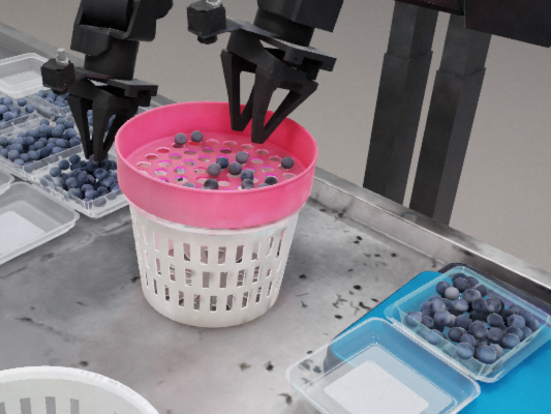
What's the length of the vector from the white basket seen at [214, 282] to the open clamshell seen at [6, 214]?
~31.3 cm
What depth would a depth sensor at the camera report for the spot at [176, 400]?
~64.1 cm
I'd like the distance from the camera to the open clamshell seen at [6, 214].
~85.8 cm
Find the depth of the white basket seen at [214, 282].
~68.6 cm
How far into the scene is the spot at [81, 365], counting from the camera?
~66.5 cm
Is the camera more than 100 cm away from the spot at [300, 59]? Answer yes or no.
no
Which lies at a shorter distance from the camera: the spot at [347, 285] or the spot at [223, 401]?
the spot at [223, 401]
